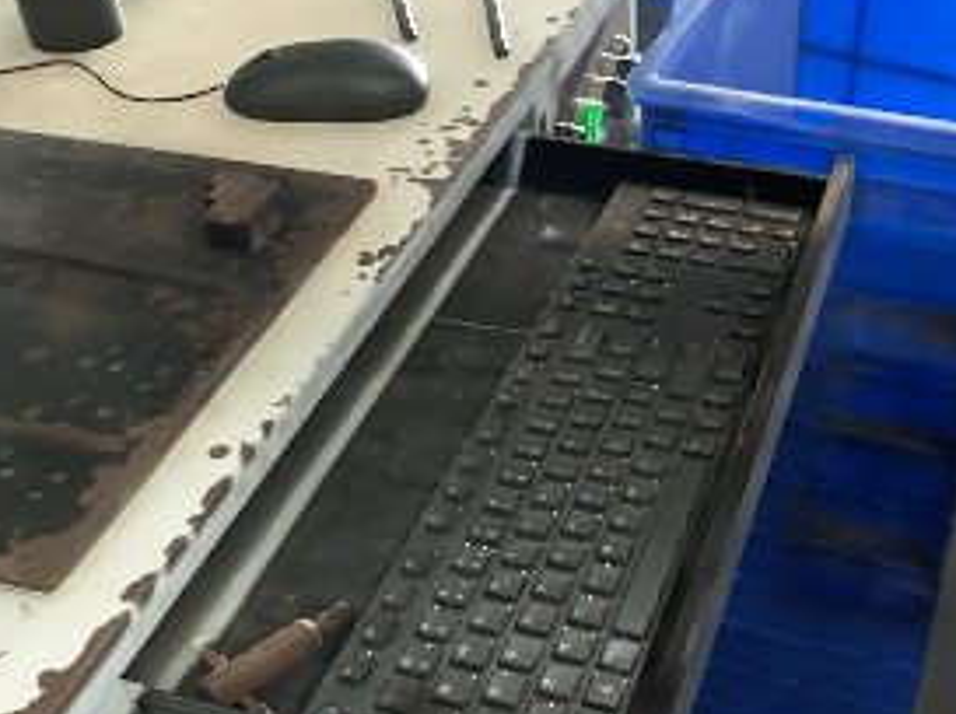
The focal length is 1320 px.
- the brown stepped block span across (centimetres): 3.9
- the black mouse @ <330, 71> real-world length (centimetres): 11.8
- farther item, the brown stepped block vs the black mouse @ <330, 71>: black mouse
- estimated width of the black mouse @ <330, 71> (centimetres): 5.1
